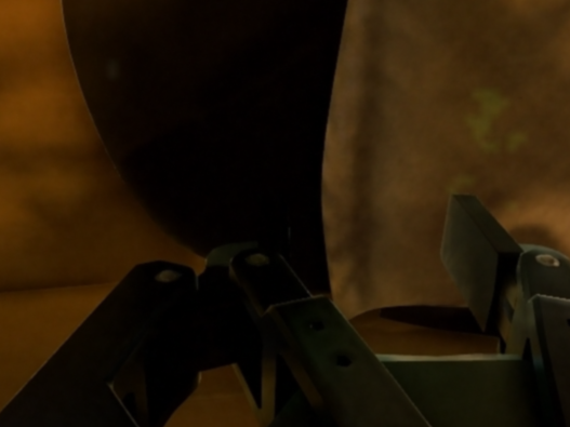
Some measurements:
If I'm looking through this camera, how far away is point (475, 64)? About 6.2 in
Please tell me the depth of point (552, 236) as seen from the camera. About 7.3 in
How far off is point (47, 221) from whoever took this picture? About 8.3 in
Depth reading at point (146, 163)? About 7.0 in
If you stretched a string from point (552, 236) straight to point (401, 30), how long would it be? About 3.4 in
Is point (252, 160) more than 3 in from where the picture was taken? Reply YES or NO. YES
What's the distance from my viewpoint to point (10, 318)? About 8.1 in
